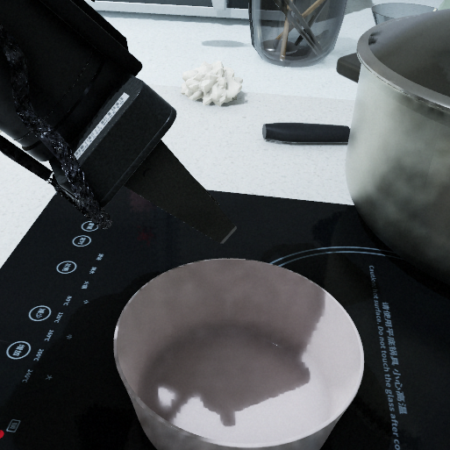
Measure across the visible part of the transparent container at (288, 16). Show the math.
Actual size ≈ 12.1 cm
Edges: (249, 16), (344, 16)
Size in pixels = 344 - 249 = 95 px
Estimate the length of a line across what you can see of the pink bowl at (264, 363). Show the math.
Actual size ≈ 11.6 cm
Edges: (131, 298), (330, 431)
Size in pixels = sqrt((330 - 131)^2 + (431 - 298)^2) = 239 px
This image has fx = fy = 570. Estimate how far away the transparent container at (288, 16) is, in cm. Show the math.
Distance = focal length * actual size / size in pixels = 570 * 12.1 / 95 = 72.6 cm
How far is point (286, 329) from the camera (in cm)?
32.0
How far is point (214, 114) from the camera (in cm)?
61.8
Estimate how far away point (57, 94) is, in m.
0.22
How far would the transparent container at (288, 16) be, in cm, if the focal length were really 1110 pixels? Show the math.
Distance = focal length * actual size / size in pixels = 1110 * 12.1 / 95 = 141.4 cm
